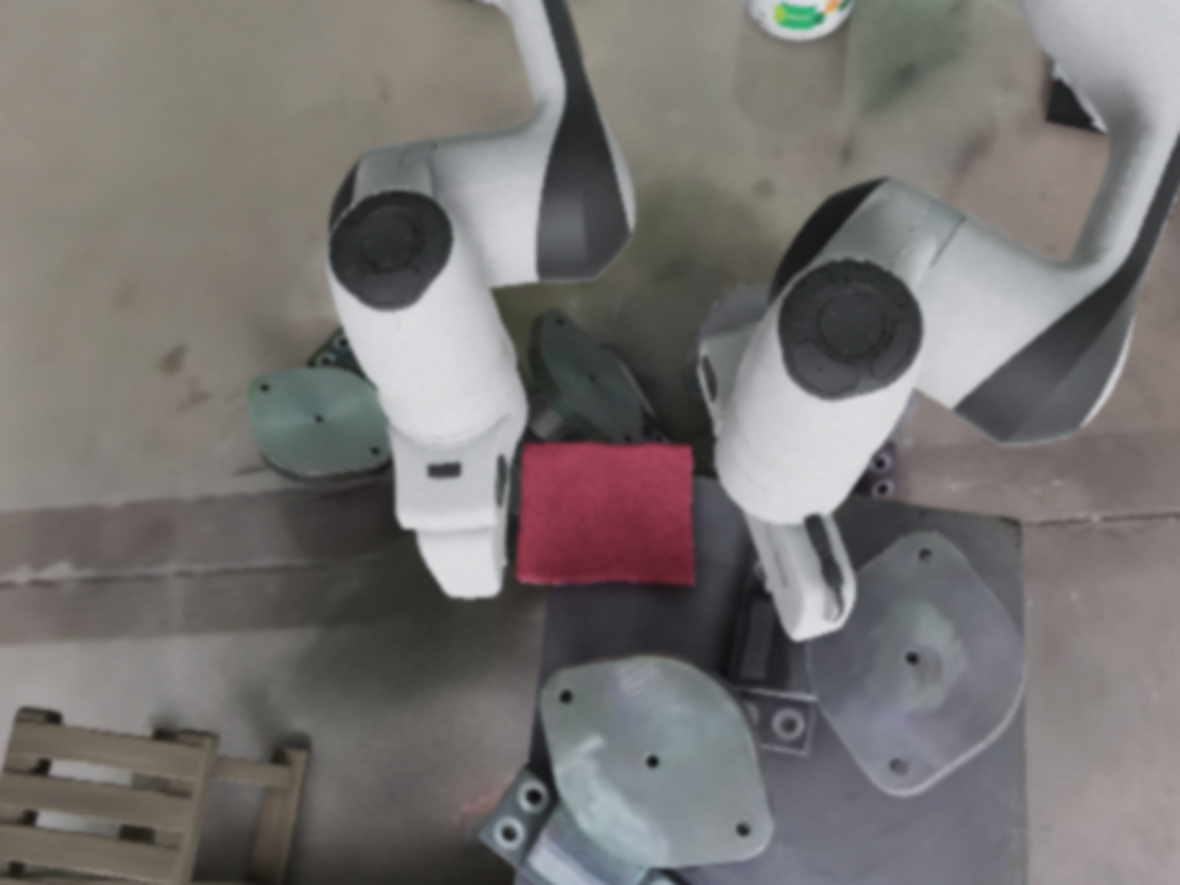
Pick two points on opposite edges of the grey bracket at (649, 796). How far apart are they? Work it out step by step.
Real size: about 15.5 cm
Edge pixels: (541, 710), (728, 860)
Size in the image = sqrt((728 - 541)^2 + (860 - 710)^2) = 240 px
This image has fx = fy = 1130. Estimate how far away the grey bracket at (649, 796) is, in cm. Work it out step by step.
Depth = focal length * real size / size in the image = 1130 * 15.5 / 240 = 73.0 cm
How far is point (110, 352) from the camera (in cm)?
131.2
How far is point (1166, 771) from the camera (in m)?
1.084
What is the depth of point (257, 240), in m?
1.340
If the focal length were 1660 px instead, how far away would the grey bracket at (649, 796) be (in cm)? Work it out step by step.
Depth = focal length * real size / size in the image = 1660 * 15.5 / 240 = 107.2 cm
